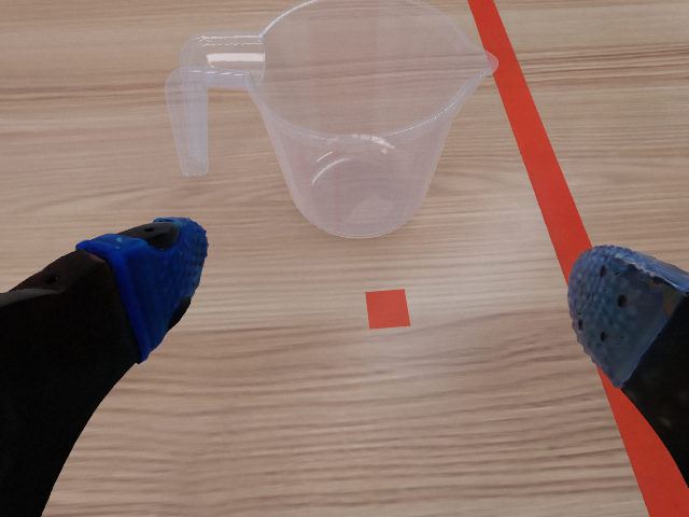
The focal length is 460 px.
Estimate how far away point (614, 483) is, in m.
0.183
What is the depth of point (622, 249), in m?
0.101
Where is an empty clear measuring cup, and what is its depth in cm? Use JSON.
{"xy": [347, 161], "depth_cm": 17.3}
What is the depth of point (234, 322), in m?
0.220
